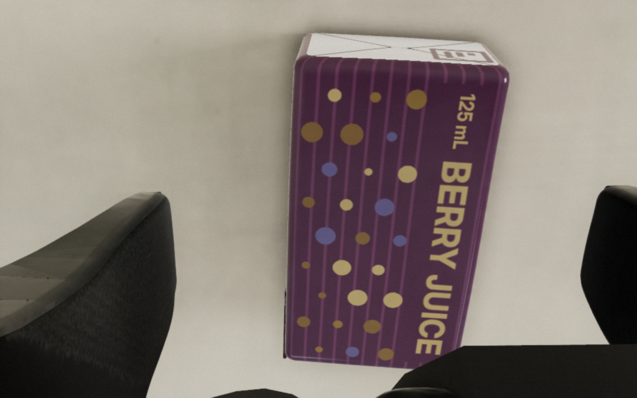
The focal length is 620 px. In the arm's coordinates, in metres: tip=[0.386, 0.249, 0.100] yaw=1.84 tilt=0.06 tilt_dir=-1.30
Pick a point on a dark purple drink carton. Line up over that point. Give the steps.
Dark purple drink carton: at (386, 253)
Spot straight below the gripper: (376, 158)
Offset right in the image ≈ 0.004 m
Offset up in the image ≈ -0.026 m
Image right, in the arm's axes = (cos(yaw), sin(yaw)) = (cos(1.84), sin(1.84)) = (-0.266, 0.964)
Image up, in the arm's axes = (-sin(yaw), cos(yaw)) = (-0.964, -0.266)
Move = offset right × image right + offset up × image up = 0.004 × (-0.266, 0.964) + (-0.026) × (-0.964, -0.266) = (0.024, 0.011) m
Target = tip + move = (0.386, 0.249) + (0.024, 0.011) = (0.410, 0.260) m
Length of the move = √(0.024² + 0.011²) = 0.026 m
Lined up already (within 0.02 m)? 0.026 ≥ 0.02, so no
